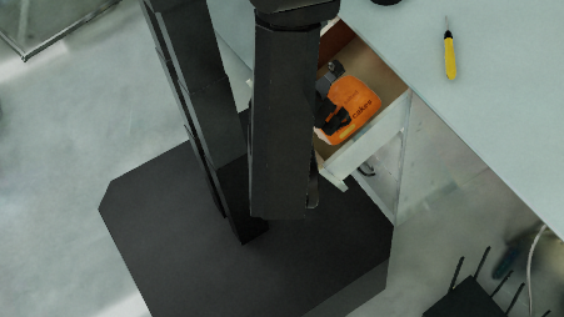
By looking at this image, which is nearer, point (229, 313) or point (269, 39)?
point (269, 39)

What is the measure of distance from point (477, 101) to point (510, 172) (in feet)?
0.517

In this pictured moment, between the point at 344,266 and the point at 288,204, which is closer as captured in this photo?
the point at 288,204

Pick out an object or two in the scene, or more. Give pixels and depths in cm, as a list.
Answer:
- yellow handled screwdriver [450, 75]: 108.2 cm
- desk drawer [385, 187]: 163.5 cm

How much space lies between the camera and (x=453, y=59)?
1100 millimetres

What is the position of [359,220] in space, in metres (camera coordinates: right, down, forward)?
(0.196, 0.156, 1.487)

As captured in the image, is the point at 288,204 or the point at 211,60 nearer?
the point at 288,204

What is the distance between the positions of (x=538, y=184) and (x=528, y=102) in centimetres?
17.2

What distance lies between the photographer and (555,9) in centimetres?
116.8

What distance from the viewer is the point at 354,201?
4.981 feet

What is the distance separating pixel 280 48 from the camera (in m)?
0.748

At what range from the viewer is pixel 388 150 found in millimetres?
1485

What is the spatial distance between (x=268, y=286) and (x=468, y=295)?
542 millimetres

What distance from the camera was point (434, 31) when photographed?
1.166m

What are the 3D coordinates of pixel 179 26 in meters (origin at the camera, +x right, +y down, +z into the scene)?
(-0.152, -0.197, 0.884)

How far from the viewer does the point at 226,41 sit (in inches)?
84.90

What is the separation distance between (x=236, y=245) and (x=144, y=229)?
0.813ft

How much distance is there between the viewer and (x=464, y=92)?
1074 mm
